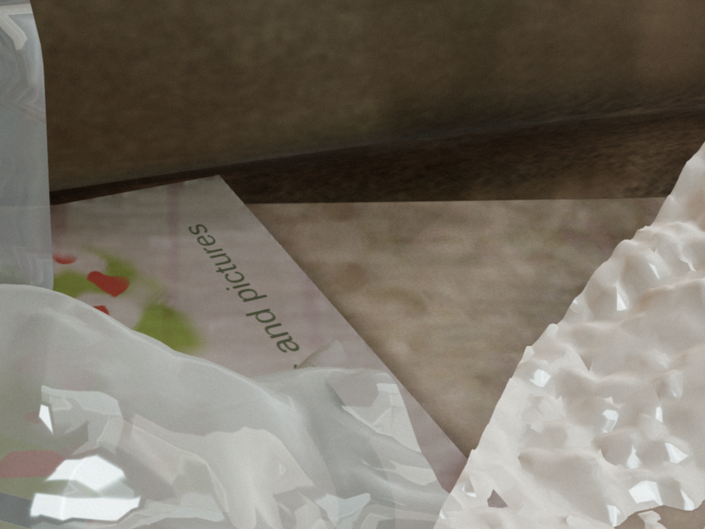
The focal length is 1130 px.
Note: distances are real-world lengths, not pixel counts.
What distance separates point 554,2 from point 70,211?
14.4 cm

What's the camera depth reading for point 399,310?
28.3 cm

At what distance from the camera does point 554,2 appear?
30.8 cm

